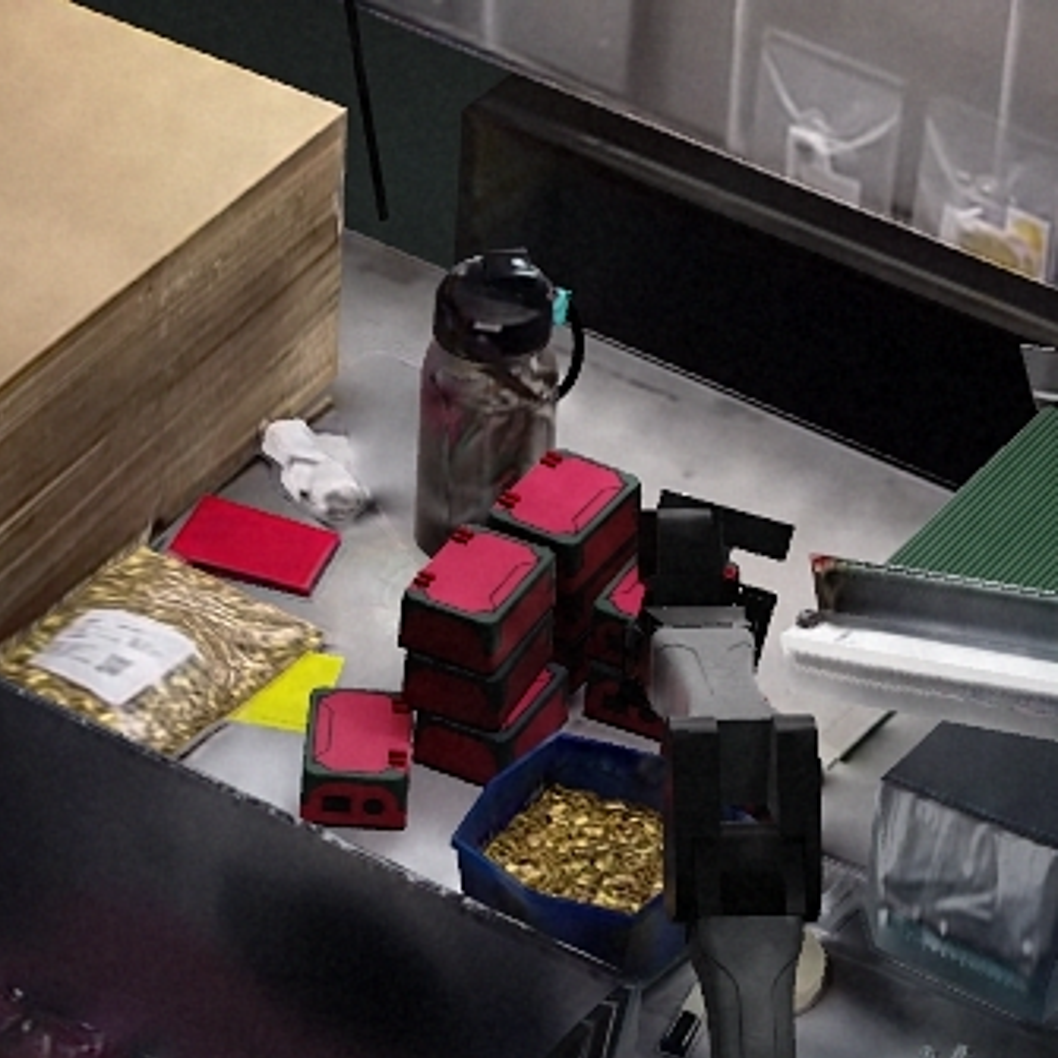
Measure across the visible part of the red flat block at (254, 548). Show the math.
Real size ≈ 11.2 cm
Opposite edges: (183, 527), (325, 569)
Apparent size = sqrt((325 - 183)^2 + (569 - 527)^2) = 148 px
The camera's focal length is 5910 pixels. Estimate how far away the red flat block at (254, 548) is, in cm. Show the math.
Depth = focal length * real size / apparent size = 5910 * 11.2 / 148 = 447.2 cm
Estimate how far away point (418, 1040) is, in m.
3.913
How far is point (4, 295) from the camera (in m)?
4.113
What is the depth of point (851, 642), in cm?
388.5
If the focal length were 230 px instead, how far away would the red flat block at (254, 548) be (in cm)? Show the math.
Depth = focal length * real size / apparent size = 230 * 11.2 / 148 = 17.4 cm
